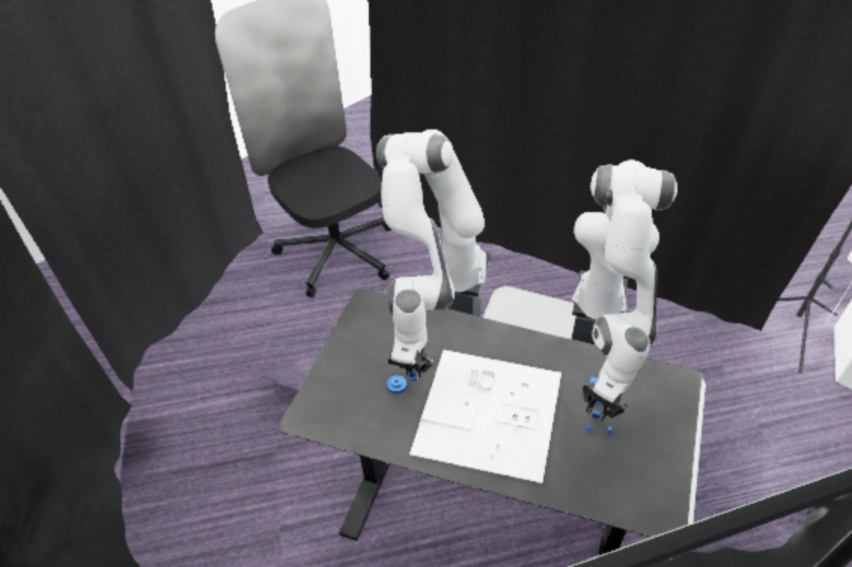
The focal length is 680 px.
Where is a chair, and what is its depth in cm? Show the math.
Pixel: (295, 149)
Edge pixels: (248, 158), (347, 132)
Size in pixels = sqrt((347 - 248)^2 + (158 - 132)^2) = 102 px
True size ≈ 50.2 cm
Depth = focal length * true size / size in pixels = 680 * 50.2 / 102 = 334.7 cm
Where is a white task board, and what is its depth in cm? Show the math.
Pixel: (492, 408)
Edge pixels: (426, 403), (552, 428)
Size in pixels = sqrt((552 - 426)^2 + (428 - 403)^2) = 128 px
True size ≈ 38.4 cm
Depth = focal length * true size / size in pixels = 680 * 38.4 / 128 = 204.0 cm
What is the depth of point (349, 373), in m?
2.134
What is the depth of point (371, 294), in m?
2.362
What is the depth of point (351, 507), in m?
2.583
